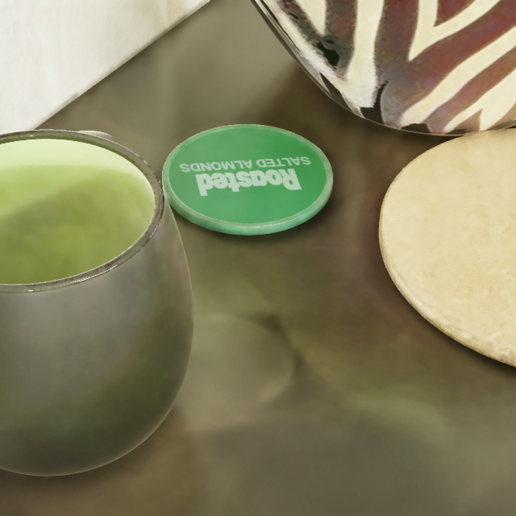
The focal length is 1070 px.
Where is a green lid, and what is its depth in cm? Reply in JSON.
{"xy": [247, 164], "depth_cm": 56.2}
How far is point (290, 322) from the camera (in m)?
0.486
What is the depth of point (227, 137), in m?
0.579
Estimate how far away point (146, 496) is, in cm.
40.9
